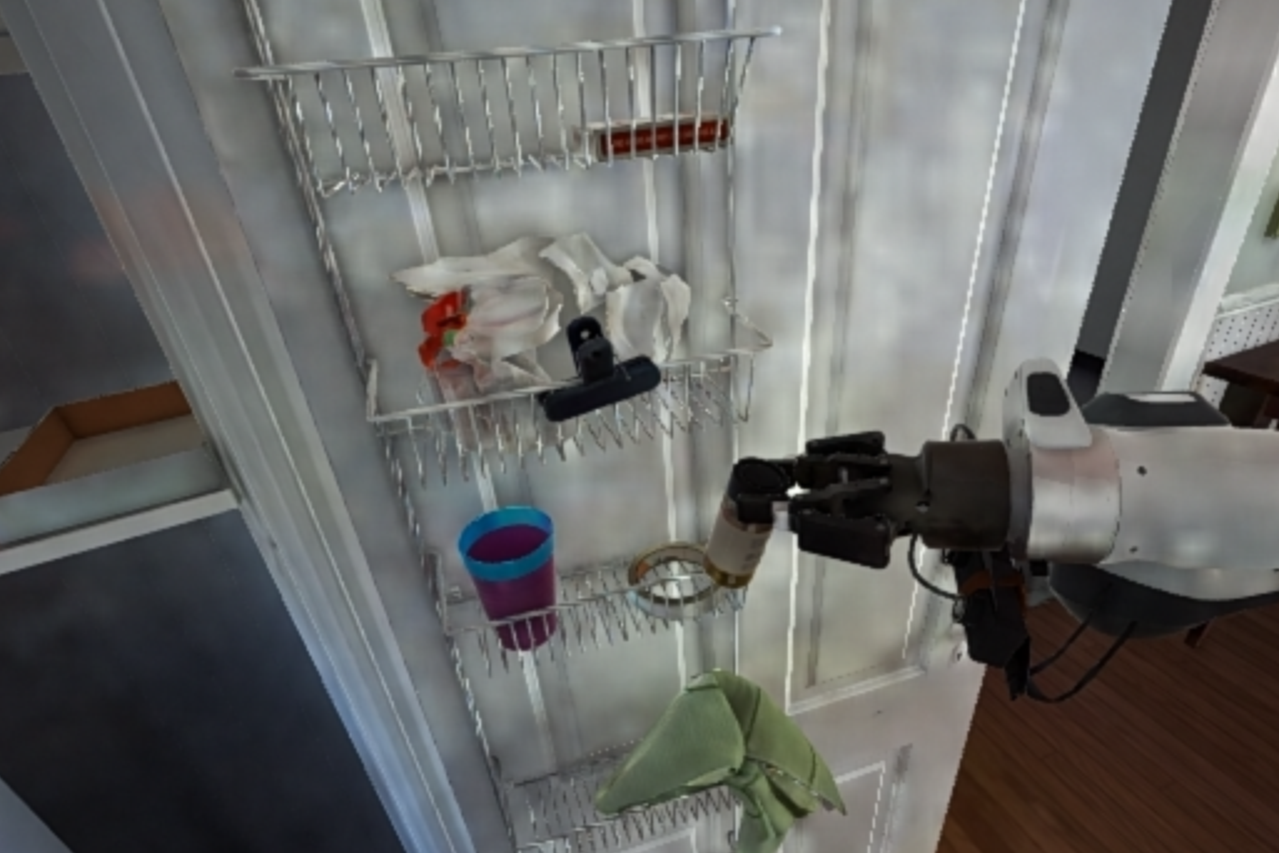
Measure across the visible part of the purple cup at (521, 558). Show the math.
True size ≈ 6.9 cm
Endpoints: (468, 572), (553, 550)
Apparent size = √((553 - 468)² + (572 - 550)²) = 88 px
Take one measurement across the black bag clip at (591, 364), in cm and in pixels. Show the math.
True size ≈ 6.2 cm
Endpoints: (575, 319), (606, 406)
Apparent size = √((606 - 575)² + (406 - 319)²) = 92 px
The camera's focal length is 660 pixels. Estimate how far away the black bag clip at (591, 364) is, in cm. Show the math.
Depth = focal length × true size / apparent size = 660 × 6.2 / 92 = 44.5 cm
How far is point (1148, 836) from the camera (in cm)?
143.9
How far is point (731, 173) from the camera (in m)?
0.503
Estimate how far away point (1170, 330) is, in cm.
162.4
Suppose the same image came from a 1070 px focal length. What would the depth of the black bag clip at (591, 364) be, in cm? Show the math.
Depth = focal length × true size / apparent size = 1070 × 6.2 / 92 = 72.1 cm
